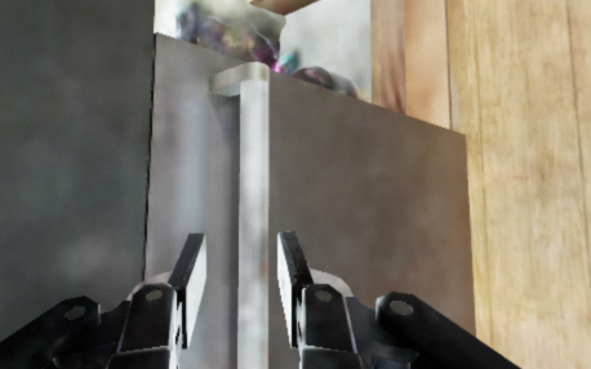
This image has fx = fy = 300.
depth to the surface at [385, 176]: 33.0 cm
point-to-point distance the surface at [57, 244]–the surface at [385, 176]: 29.0 cm
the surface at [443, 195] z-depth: 49.2 cm
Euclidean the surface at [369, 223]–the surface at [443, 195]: 23.8 cm
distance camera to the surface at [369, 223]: 30.4 cm
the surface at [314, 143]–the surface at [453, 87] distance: 61.0 cm
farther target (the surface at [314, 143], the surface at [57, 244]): the surface at [314, 143]
